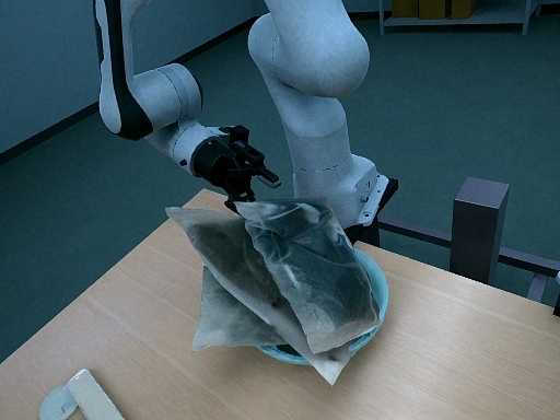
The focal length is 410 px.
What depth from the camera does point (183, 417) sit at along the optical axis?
59.0 cm

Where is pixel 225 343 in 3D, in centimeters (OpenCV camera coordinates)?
(-7.0, 17.3, 52.9)

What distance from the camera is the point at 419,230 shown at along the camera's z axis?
5.180 feet

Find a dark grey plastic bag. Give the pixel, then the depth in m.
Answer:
[303,242], 0.608 m

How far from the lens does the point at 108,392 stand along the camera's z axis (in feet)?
2.127

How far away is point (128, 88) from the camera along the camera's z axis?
0.642 meters

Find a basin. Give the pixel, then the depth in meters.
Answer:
(383, 286), 0.595 meters

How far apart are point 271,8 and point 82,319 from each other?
2.125 feet

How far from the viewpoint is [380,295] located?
1.949ft

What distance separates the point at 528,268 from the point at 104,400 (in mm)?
1337

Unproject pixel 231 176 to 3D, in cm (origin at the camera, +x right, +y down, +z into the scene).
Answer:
(-8.4, -5.8, 71.1)

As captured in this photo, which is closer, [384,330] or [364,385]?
[364,385]

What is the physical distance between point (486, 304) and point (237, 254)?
38.7 cm

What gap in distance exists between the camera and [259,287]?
571 mm

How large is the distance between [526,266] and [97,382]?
133.0cm

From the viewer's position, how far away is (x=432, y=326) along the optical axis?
0.619 metres

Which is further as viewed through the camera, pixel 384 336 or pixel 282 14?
pixel 384 336

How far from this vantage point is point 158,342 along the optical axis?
70.3cm

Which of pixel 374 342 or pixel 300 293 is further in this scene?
pixel 374 342
